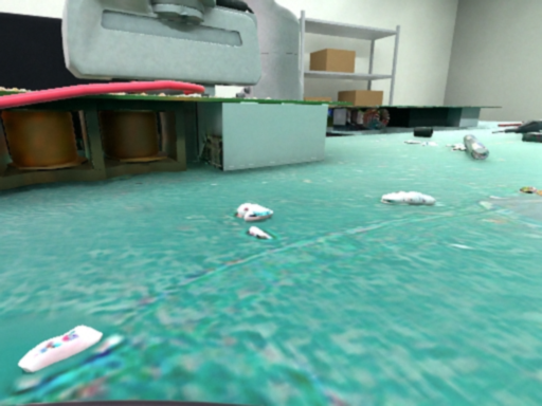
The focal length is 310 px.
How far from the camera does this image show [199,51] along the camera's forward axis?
32.4cm

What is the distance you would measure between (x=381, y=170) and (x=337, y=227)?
9.5 centimetres

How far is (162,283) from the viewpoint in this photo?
0.198 feet

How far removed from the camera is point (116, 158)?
15.5 cm

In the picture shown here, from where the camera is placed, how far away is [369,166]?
0.598 feet

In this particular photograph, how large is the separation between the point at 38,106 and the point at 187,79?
218mm

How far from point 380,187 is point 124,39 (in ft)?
0.896

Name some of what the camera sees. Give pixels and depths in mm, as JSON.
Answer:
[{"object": "red probe cord", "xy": [127, 87], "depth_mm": 126}, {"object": "clear plastic sheet", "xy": [521, 205], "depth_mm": 99}, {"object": "circuit board", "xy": [282, 123], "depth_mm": 175}]

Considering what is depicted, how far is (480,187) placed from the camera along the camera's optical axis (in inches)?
5.19

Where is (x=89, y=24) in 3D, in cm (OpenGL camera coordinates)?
(-15.4, 15.1, -26.2)

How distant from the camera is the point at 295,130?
182 mm

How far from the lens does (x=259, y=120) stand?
0.545 ft

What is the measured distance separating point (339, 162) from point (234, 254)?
5.54 inches

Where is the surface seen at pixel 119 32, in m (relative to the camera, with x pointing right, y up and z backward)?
(-0.136, 0.153, -0.278)

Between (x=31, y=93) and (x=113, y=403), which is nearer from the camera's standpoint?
(x=113, y=403)

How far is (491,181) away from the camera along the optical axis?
14.3 centimetres

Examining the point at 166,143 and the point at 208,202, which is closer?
the point at 208,202

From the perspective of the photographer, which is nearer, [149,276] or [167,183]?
[149,276]
